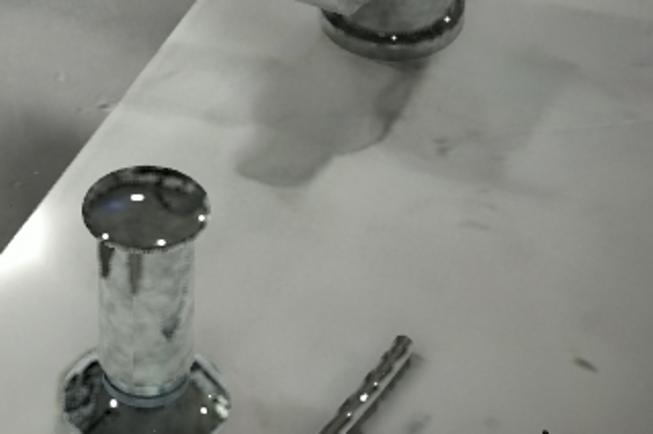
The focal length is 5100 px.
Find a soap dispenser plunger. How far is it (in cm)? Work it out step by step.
Position in the image: (156, 232)
Edge pixels: (146, 166), (146, 386)
Span in pixels = 386 − 166 = 220 px
Actual span ≈ 6.9 cm
Depth = focal length × actual span / span in pixels = 5100 × 6.9 / 220 = 160.0 cm
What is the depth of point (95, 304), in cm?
160.4
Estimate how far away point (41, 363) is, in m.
1.583
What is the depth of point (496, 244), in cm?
162.3
